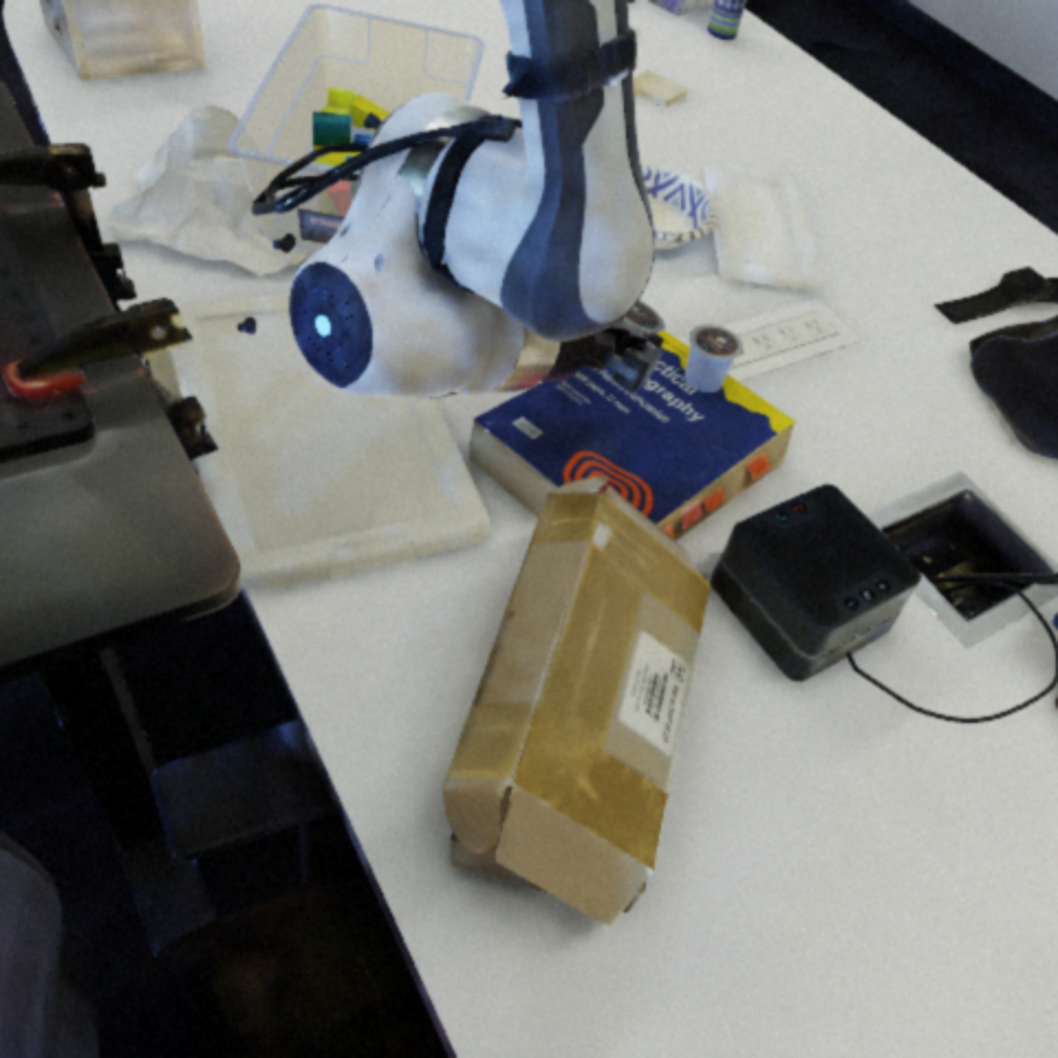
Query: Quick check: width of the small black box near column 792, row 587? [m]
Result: 0.138 metres.
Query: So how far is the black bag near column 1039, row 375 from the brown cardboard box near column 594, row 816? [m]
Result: 0.718 metres.
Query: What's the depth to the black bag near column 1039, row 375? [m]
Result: 1.043 metres.
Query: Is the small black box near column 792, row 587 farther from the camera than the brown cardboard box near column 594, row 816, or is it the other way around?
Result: The small black box.
